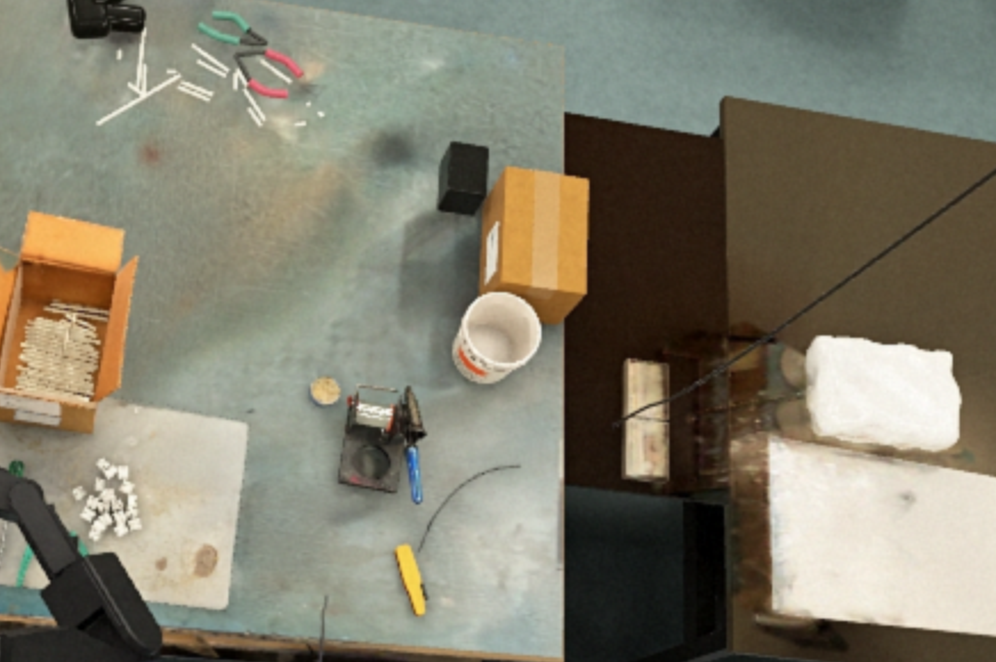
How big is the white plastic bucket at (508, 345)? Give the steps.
Actual span ≈ 17.1 cm
Edge pixels: (476, 381), (518, 296)
Apparent span = sqrt((518 - 476)^2 + (381 - 296)^2) = 95 px
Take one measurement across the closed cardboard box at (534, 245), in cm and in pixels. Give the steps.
Actual span ≈ 19.8 cm
Edge pixels: (482, 244), (586, 246)
Apparent span = sqrt((586 - 482)^2 + (246 - 244)^2) = 104 px
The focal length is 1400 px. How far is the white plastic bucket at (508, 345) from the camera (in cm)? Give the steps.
Distance = focal length * actual span / apparent span = 1400 * 17.1 / 95 = 252.0 cm
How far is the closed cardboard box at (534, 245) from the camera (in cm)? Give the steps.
Distance = focal length * actual span / apparent span = 1400 * 19.8 / 104 = 266.5 cm
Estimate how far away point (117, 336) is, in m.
2.226
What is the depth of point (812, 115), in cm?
296.8
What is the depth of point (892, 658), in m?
2.605
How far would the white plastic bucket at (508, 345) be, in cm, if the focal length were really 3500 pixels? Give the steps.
Distance = focal length * actual span / apparent span = 3500 * 17.1 / 95 = 630.0 cm
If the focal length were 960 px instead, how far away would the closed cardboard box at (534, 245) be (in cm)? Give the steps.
Distance = focal length * actual span / apparent span = 960 * 19.8 / 104 = 182.8 cm
